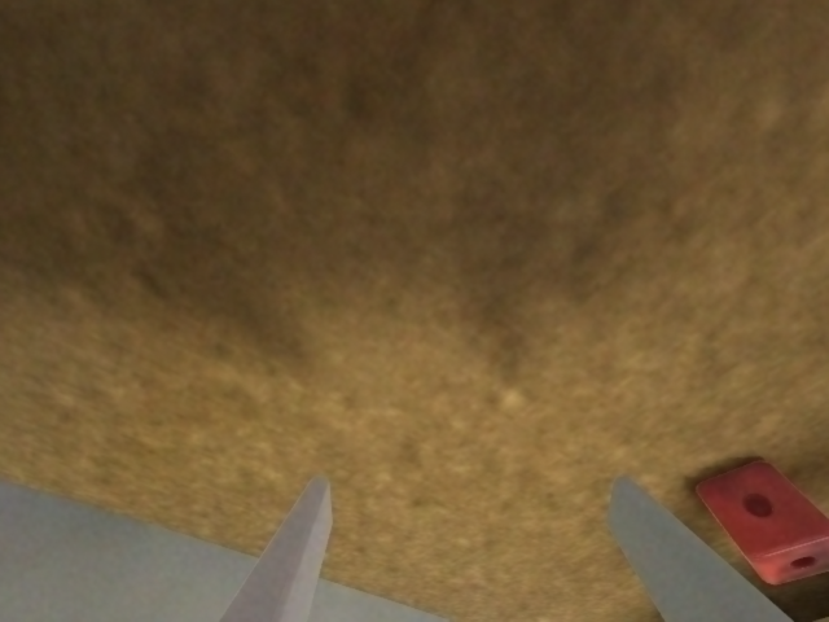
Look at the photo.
Please estimate how far the red block seen at (771, 539) lies ahead of the gripper tips along its pointing axis.
(A) 3.3 centimetres (B) 1.6 centimetres
=> (A)
How far ahead of your fingertips is the surface at (237, 170), counting only the way the gripper faces?
(A) 0.6 centimetres (B) 2.8 centimetres (C) 1.3 centimetres (D) 5.9 centimetres
=> (B)
Need to align with the surface at (237, 170): what's my horizontal and vertical correction?
(A) right: 6.5 centimetres and up: 8.7 centimetres (B) left: 6.5 centimetres and down: 8.7 centimetres (C) right: 6.5 centimetres and down: 8.7 centimetres (D) left: 6.5 centimetres and up: 8.7 centimetres
=> (D)
